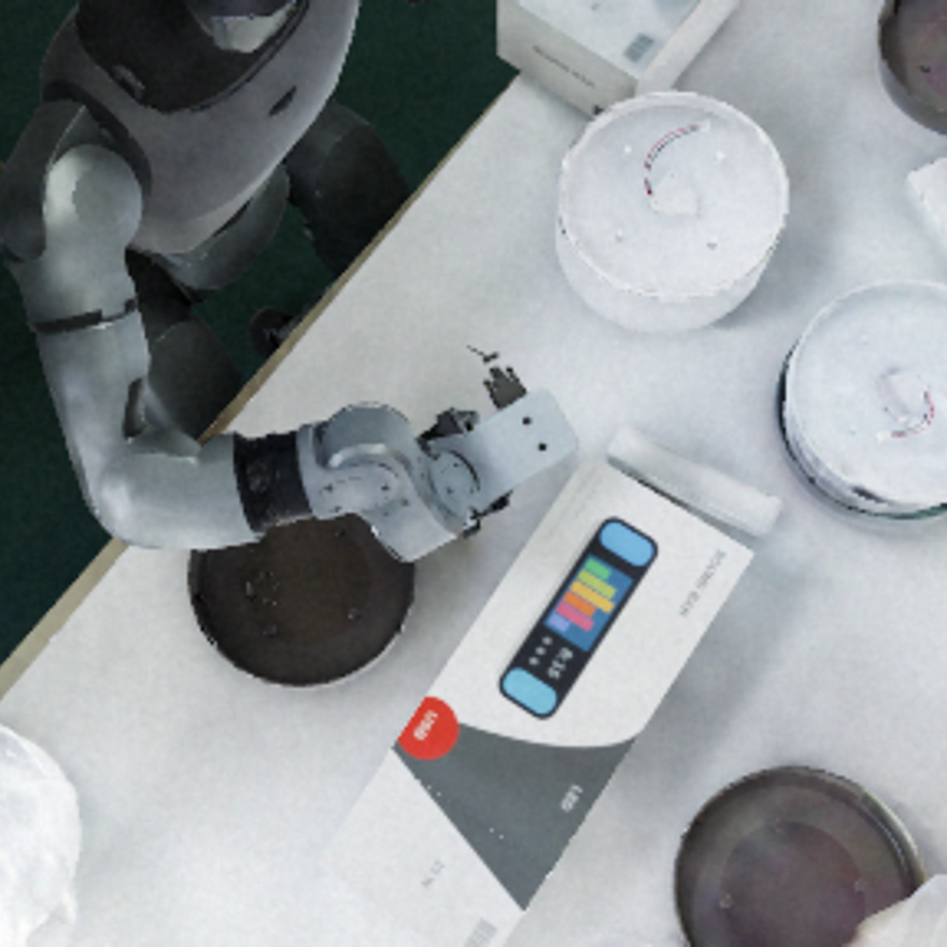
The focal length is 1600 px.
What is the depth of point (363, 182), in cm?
140.5
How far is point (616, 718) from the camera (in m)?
1.095
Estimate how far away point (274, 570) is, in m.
1.247
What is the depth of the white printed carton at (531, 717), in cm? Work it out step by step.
Real size: about 34.8 cm
Opposite edges: (398, 921), (672, 503)
Size in the image = sqrt((672 - 398)^2 + (921 - 503)^2) = 500 px
Distance from the camera = focal length * real size / size in the image = 1600 * 34.8 / 500 = 111.4 cm
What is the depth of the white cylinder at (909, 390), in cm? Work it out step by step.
Real size: about 17.5 cm
Opposite edges: (909, 280), (909, 512)
Size in the image = 512 - 280 = 232 px
Distance from the camera = focal length * real size / size in the image = 1600 * 17.5 / 232 = 120.7 cm
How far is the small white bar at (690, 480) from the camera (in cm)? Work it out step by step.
Real size: about 13.4 cm
Opposite edges: (612, 442), (775, 522)
Size in the image = sqrt((775 - 612)^2 + (522 - 442)^2) = 182 px
Distance from the camera = focal length * real size / size in the image = 1600 * 13.4 / 182 = 117.8 cm
